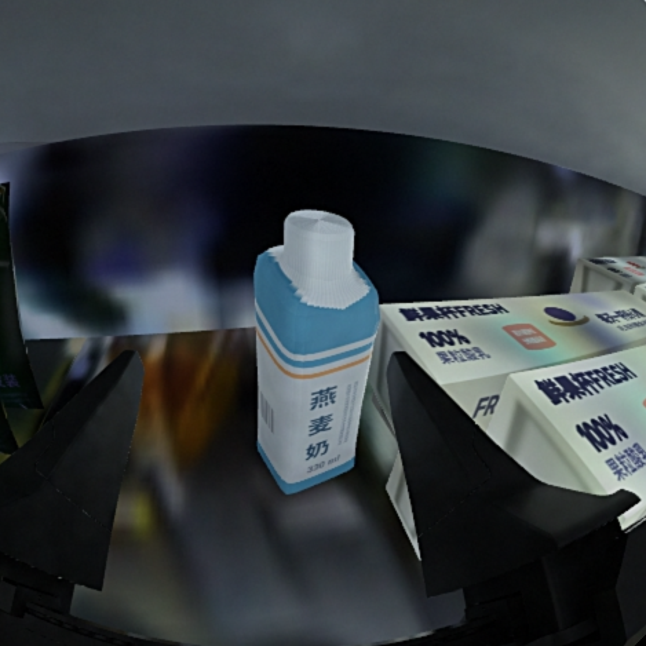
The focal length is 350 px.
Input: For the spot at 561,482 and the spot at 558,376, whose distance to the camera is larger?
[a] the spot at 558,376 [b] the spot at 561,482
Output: [a] the spot at 558,376
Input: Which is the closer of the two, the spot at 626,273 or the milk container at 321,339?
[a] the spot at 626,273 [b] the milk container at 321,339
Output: [b] the milk container at 321,339
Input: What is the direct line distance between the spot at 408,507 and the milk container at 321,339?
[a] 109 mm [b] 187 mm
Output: [a] 109 mm
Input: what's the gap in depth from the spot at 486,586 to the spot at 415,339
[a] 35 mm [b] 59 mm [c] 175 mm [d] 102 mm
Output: [d] 102 mm
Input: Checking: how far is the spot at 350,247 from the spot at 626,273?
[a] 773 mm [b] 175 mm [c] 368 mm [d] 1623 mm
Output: [c] 368 mm
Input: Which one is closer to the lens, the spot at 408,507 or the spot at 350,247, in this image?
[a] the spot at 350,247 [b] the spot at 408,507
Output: [a] the spot at 350,247
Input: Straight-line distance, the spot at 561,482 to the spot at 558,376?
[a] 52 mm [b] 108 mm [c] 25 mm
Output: [a] 52 mm
